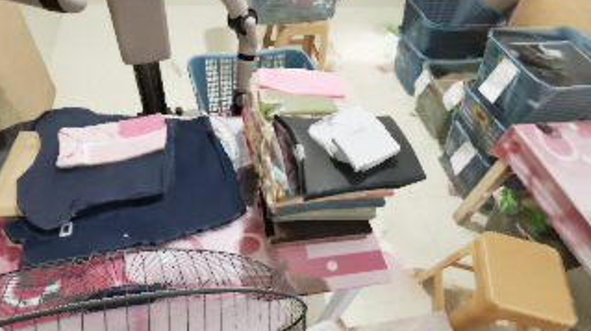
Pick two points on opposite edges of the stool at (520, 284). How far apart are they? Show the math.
Physical span ≈ 44.2 cm
Edge pixels: (452, 329), (561, 258)
Span in the image = sqrt((561 - 452)^2 + (329 - 258)^2) = 130 px
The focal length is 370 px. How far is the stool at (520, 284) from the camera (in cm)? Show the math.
Depth = focal length * physical span / span in the image = 370 * 44.2 / 130 = 125.8 cm
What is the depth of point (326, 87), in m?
1.115
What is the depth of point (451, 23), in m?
2.536
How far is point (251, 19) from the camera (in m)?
1.214
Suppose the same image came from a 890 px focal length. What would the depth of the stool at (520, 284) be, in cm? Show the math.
Depth = focal length * physical span / span in the image = 890 * 44.2 / 130 = 302.6 cm
